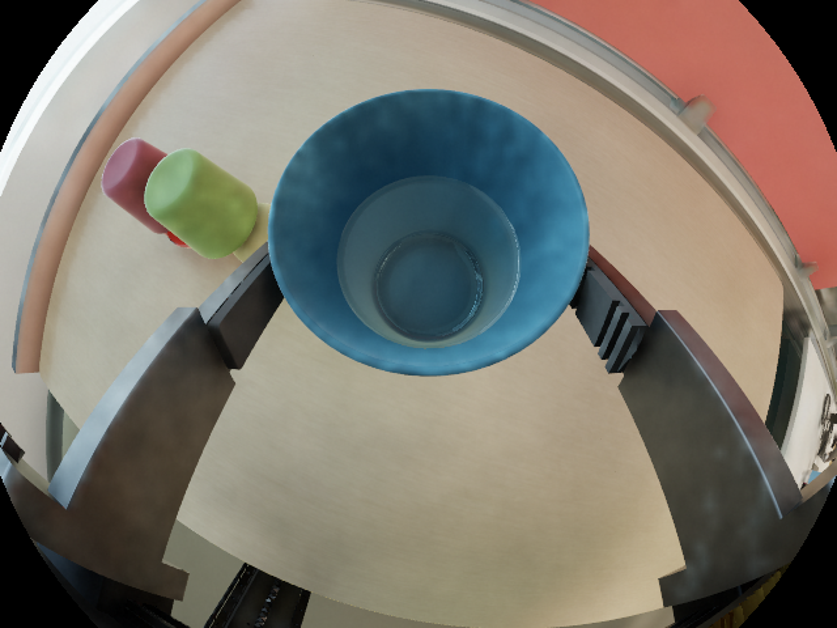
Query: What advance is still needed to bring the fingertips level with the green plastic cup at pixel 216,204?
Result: 0.098 m.
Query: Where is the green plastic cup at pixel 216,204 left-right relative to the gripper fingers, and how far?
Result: Left 0.151 m.
